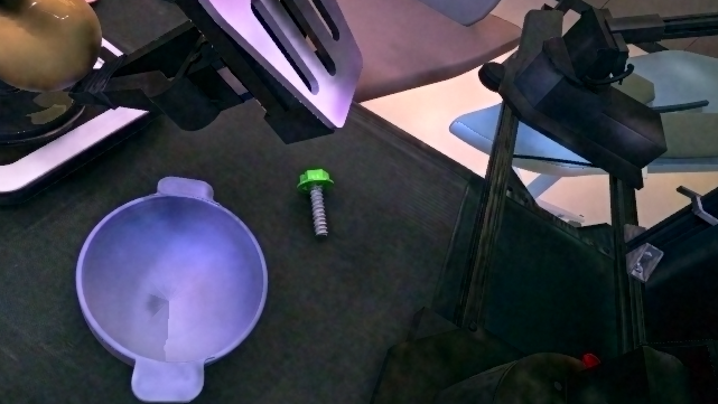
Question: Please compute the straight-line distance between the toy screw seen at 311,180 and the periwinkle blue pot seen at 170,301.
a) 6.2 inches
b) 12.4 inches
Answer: a

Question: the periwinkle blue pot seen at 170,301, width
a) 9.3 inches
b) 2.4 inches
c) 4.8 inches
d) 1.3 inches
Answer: c

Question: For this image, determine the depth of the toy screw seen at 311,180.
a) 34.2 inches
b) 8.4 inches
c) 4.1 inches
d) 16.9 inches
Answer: d

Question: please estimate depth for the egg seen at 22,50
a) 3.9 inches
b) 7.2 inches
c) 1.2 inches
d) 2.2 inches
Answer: b

